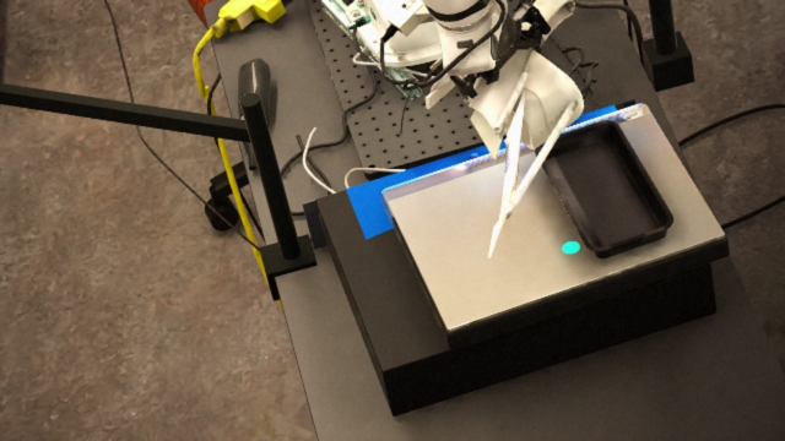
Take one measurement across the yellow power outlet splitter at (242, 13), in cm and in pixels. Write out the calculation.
Real size ≈ 10.4 cm
Edge pixels: (217, 21), (281, 3)
Size in pixels = √((281 - 217)² + (21 - 3)²) = 66 px
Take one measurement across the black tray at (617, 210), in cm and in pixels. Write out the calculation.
Real size ≈ 12.3 cm
Edge pixels: (566, 211), (645, 168)
Size in pixels = √((645 - 566)² + (211 - 168)²) = 90 px
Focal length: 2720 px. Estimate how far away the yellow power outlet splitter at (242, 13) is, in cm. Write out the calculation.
Depth = focal length · real size / size in pixels = 2720 · 10.4 / 66 = 428.6 cm
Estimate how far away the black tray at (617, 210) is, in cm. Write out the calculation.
Depth = focal length · real size / size in pixels = 2720 · 12.3 / 90 = 371.7 cm
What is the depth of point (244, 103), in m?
3.588
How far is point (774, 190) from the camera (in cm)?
482.9
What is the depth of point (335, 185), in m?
3.882
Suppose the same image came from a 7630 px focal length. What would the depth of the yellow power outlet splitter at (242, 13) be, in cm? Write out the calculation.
Depth = focal length · real size / size in pixels = 7630 · 10.4 / 66 = 1202.3 cm
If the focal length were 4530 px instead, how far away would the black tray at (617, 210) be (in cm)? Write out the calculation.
Depth = focal length · real size / size in pixels = 4530 · 12.3 / 90 = 619.1 cm
